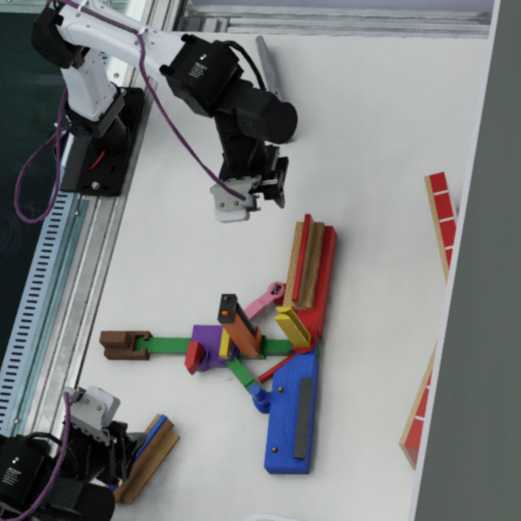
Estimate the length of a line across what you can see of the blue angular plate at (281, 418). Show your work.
True span ≈ 16.3 cm
Edges: (277, 473), (287, 361)
Apparent span = sqrt((287 - 277)^2 + (473 - 361)^2) = 112 px
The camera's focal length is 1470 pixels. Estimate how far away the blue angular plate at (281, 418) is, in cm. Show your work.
Depth = focal length * true span / apparent span = 1470 * 16.3 / 112 = 213.9 cm
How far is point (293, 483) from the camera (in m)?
2.079
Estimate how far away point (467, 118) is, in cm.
228.9
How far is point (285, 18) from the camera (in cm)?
250.5
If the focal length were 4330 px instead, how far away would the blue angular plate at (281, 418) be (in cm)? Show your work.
Depth = focal length * true span / apparent span = 4330 * 16.3 / 112 = 630.2 cm
